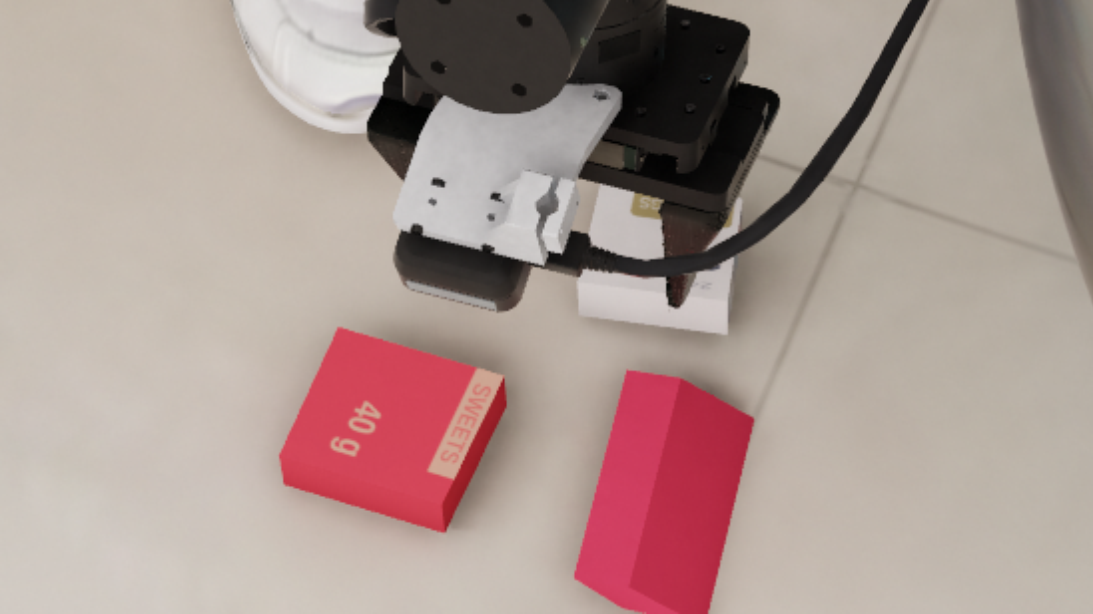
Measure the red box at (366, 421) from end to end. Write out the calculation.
Physical span ≈ 6.5 cm
Endpoints: (303, 402), (480, 456)
Span in pixels = √((480 - 303)² + (456 - 402)²) = 185 px
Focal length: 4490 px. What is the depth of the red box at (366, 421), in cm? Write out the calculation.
Depth = focal length · physical span / span in pixels = 4490 · 6.5 / 185 = 157.8 cm
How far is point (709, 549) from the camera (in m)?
1.57
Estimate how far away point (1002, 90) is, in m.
1.67
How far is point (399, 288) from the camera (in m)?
1.62
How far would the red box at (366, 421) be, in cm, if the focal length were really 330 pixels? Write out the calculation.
Depth = focal length · physical span / span in pixels = 330 · 6.5 / 185 = 11.6 cm
